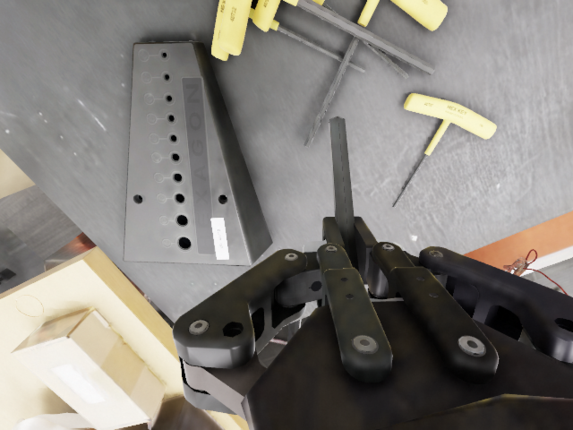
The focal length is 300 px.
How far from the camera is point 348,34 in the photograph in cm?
23.5

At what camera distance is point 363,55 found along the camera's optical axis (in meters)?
0.241

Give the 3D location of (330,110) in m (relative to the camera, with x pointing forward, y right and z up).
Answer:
(0.261, 0.039, 0.092)

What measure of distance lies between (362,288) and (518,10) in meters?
0.263

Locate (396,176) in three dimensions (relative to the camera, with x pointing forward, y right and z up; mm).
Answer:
(283, 105, 37)

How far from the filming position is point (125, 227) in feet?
0.927

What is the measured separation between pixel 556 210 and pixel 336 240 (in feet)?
0.919

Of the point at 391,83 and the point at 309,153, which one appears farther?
the point at 309,153

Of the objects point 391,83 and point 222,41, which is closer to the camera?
point 222,41

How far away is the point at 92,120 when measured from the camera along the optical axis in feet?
0.918

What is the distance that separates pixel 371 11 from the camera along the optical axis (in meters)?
0.217

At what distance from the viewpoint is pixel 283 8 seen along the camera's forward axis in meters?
0.231

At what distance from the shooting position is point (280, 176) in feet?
0.956

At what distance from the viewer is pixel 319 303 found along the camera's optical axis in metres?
0.128

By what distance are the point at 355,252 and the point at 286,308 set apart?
4.9 centimetres

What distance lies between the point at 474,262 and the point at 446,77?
0.636 ft

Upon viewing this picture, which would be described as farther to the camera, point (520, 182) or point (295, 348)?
point (520, 182)
